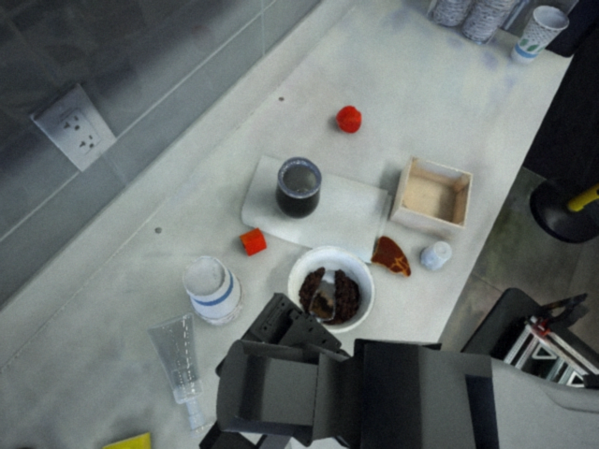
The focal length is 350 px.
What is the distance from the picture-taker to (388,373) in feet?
0.646

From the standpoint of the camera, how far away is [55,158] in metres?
0.464

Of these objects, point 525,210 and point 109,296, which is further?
point 525,210

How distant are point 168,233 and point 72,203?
0.635 ft

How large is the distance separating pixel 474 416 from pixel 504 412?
0.063 ft

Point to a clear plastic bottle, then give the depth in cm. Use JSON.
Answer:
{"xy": [178, 348], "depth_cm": 56.6}

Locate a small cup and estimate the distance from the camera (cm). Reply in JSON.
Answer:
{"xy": [435, 255], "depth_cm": 66.2}

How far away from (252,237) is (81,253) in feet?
0.965

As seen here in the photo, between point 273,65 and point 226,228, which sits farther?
point 273,65

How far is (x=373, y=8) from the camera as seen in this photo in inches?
40.21

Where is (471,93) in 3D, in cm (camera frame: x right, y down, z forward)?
(44.7, -34.2, 90.7)

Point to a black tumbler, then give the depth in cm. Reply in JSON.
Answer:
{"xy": [301, 204], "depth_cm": 64.2}

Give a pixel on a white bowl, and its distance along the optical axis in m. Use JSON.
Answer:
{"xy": [337, 259], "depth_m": 0.660}

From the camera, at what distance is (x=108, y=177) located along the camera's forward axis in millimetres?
565

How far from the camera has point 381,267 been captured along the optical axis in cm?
69.6

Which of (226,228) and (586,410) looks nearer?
(586,410)

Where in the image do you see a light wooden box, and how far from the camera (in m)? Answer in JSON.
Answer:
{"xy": [429, 210], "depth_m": 0.751}

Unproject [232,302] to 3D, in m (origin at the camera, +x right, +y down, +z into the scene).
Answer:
(-0.108, 0.126, 0.561)

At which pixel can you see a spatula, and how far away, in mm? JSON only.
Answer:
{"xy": [325, 296], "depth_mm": 636}

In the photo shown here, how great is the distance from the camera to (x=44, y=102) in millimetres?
411

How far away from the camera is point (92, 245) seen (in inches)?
24.11

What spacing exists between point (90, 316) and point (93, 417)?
16.5 centimetres

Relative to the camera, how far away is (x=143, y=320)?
2.059 ft
